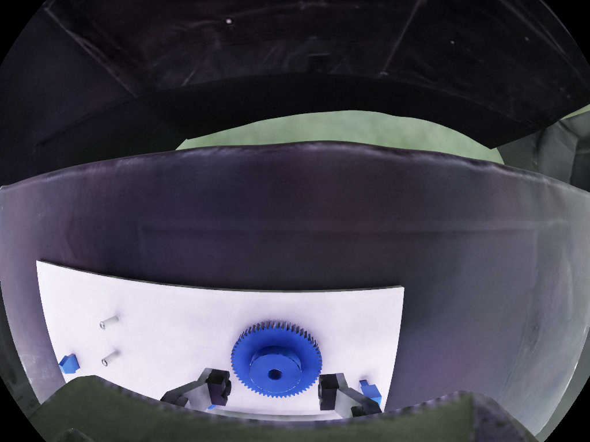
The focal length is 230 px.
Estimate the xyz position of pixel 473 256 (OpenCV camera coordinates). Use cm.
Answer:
(15.1, 3.0, 15.2)

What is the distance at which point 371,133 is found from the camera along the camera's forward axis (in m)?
0.908

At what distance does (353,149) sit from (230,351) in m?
0.167

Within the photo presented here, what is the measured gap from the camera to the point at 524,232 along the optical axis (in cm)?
15.3

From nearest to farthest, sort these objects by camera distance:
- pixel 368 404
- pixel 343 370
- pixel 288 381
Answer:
pixel 368 404 < pixel 288 381 < pixel 343 370

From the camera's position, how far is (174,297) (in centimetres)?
14.3

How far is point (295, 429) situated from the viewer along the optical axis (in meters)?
0.061

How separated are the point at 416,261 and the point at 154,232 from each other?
0.197m

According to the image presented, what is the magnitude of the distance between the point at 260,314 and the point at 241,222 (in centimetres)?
6.3

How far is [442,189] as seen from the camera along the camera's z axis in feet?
0.495

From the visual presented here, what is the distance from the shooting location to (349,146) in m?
0.149

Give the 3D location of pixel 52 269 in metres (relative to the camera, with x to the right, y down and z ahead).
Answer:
(-0.259, 0.051, 0.143)

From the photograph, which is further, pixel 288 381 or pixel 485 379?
pixel 485 379

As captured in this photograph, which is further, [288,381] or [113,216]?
[113,216]

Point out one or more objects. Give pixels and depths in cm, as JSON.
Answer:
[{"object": "blue block", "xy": [73, 357], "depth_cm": 13.5}, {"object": "large blue gear", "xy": [287, 369], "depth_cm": 12.2}]

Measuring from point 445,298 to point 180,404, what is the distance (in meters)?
0.192

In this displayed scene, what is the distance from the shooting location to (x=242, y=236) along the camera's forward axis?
0.496 feet

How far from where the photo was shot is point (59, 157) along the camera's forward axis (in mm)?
404
